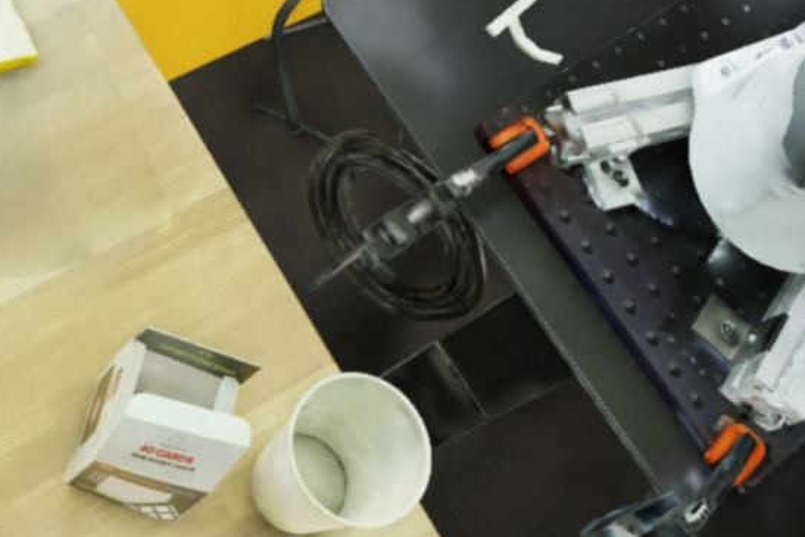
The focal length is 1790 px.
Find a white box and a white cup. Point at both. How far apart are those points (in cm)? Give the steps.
White box: at (158, 452), depth ~ 99.0 cm
White cup: at (356, 481), depth ~ 111.2 cm
Difference across the image ~ 12.8 cm
Depth difference = 111.2 - 99.0 = 12.2 cm
Total distance = sqrt(difference across the image**2 + depth difference**2) = sqrt(12.8**2 + 12.2**2) = 17.7 cm
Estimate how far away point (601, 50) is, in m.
1.318
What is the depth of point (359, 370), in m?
1.958
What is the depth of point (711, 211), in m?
1.216
